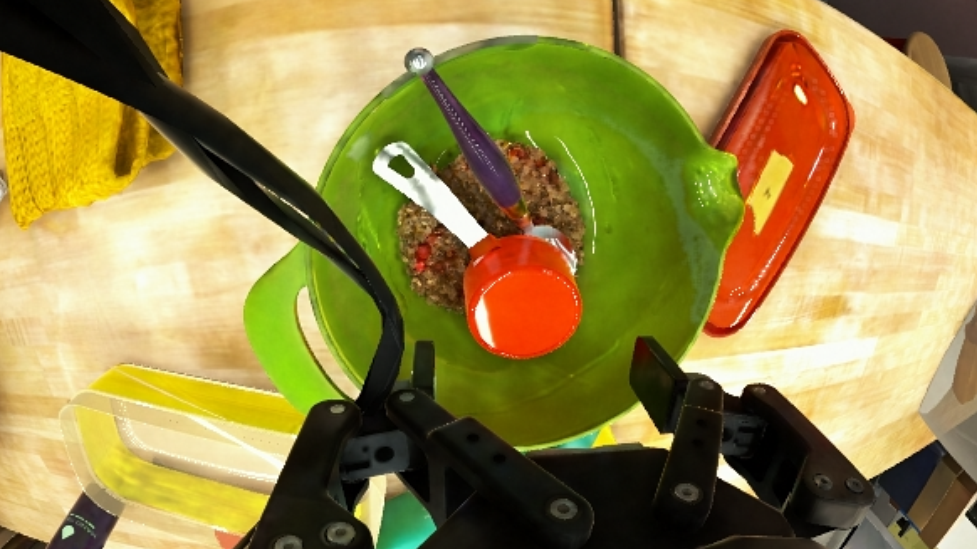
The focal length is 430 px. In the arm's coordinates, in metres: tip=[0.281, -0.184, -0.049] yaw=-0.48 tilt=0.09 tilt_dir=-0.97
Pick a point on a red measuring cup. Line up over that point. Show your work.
Red measuring cup: at (521, 286)
Going straight down, the gripper lands at: (509, 306)
Gap right in the picture ≈ 0.005 m
Gap up in the picture ≈ 0.012 m
Picture right, in the arm's axes = (cos(yaw), sin(yaw)) = (cos(-0.48), sin(-0.48)) = (0.887, -0.462)
Picture up, in the arm's axes = (-sin(yaw), cos(yaw)) = (0.462, 0.887)
Move = gap right × picture right + gap up × picture up = 0.005 × (0.887, -0.462) + 0.012 × (0.462, 0.887) = (0.010, 0.008) m
Goal = tip + move = (0.281, -0.184) + (0.010, 0.008) = (0.291, -0.176) m
Length of the move = √(0.010² + 0.008²) = 0.013 m
Lined up before the move (within 0.02 m)? 0.013 < 0.02, so yes
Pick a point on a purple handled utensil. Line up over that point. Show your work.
Purple handled utensil: at (482, 145)
Going straight down, the gripper lands at: (509, 306)
Gap right in the picture ≈ -0.016 m
Gap up in the picture ≈ 0.078 m
Picture right, in the arm's axes = (cos(yaw), sin(yaw)) = (cos(-0.48), sin(-0.48)) = (0.887, -0.462)
Picture up, in the arm's axes = (-sin(yaw), cos(yaw)) = (0.462, 0.887)
Move = gap right × picture right + gap up × picture up = -0.016 × (0.887, -0.462) + 0.078 × (0.462, 0.887) = (0.022, 0.077) m
Goal = tip + move = (0.281, -0.184) + (0.022, 0.077) = (0.303, -0.107) m
Length of the move = √(0.022² + 0.077²) = 0.080 m
Lined up before the move (within 0.02 m)? 0.080 ≥ 0.02, so no
